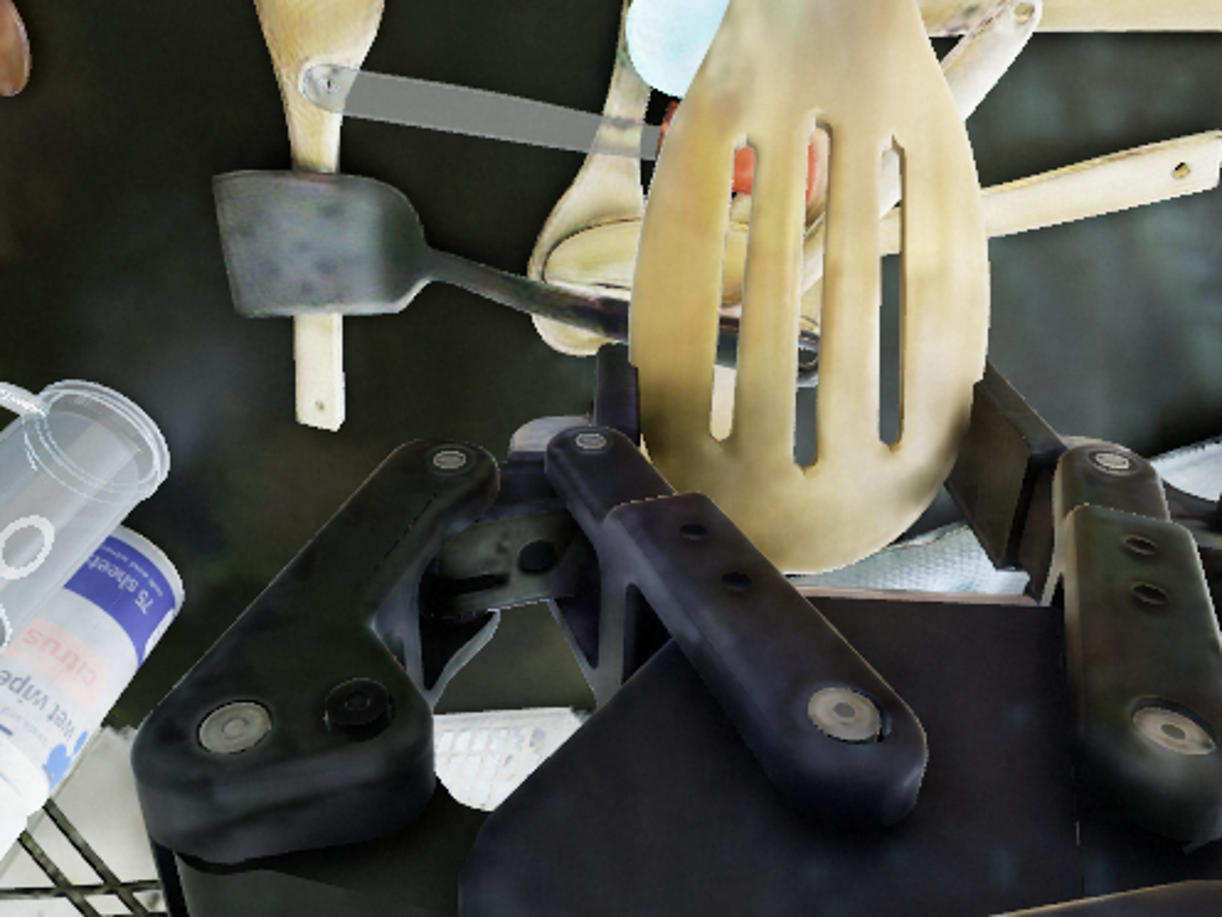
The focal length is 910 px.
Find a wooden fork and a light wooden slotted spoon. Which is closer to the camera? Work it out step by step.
Wooden fork: at (296, 8), depth: about 41.3 cm
Light wooden slotted spoon: at (836, 45), depth: about 14.6 cm
Comparison: 14.6 < 41.3
Closer to the camera: light wooden slotted spoon
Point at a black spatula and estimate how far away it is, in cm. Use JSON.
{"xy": [274, 237], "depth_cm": 46.7}
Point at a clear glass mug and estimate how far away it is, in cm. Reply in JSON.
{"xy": [33, 506], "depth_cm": 50.0}
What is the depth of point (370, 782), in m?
0.072
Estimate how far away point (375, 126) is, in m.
0.448
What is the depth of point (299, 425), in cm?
56.5
